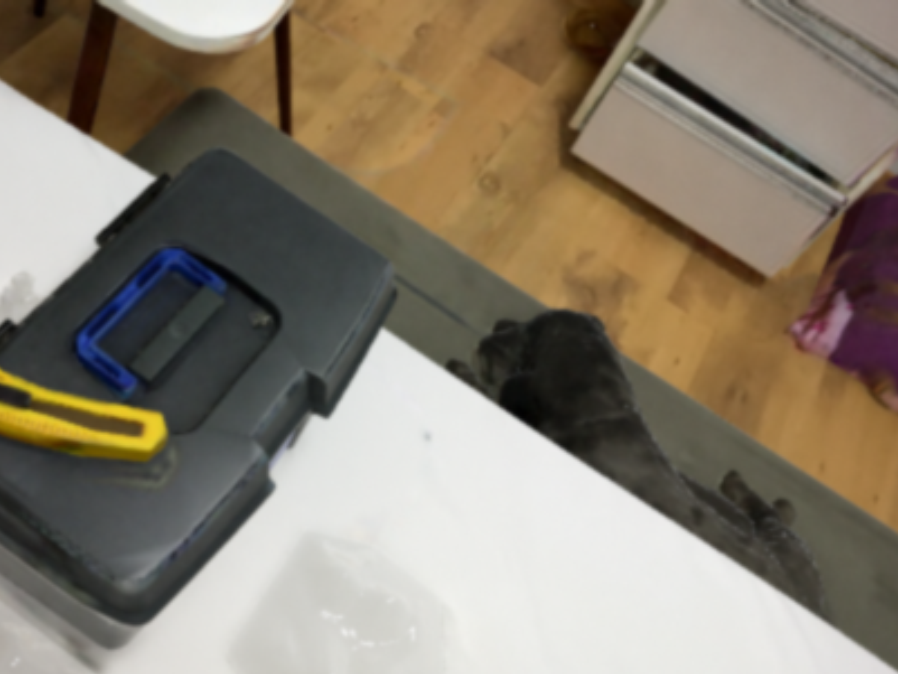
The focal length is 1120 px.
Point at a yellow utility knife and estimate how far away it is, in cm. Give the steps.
Position in the image: (70, 424)
Opposite edges: (42, 445), (58, 392)
Size in the image = sqrt((58 - 42)**2 + (445 - 392)**2) = 55 px
Real size ~ 3.6 cm
Distance = focal length * real size / size in the image = 1120 * 3.6 / 55 = 73.3 cm
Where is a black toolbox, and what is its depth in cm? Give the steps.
Position in the image: (153, 513)
Opposite edges: (53, 291), (269, 496)
Size in the image = sqrt((269 - 53)**2 + (496 - 291)**2) = 298 px
Real size ~ 21.0 cm
Distance = focal length * real size / size in the image = 1120 * 21.0 / 298 = 78.9 cm
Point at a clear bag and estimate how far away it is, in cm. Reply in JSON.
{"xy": [314, 659], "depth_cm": 80.2}
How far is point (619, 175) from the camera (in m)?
2.04
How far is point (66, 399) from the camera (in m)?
0.72
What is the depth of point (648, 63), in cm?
202.4
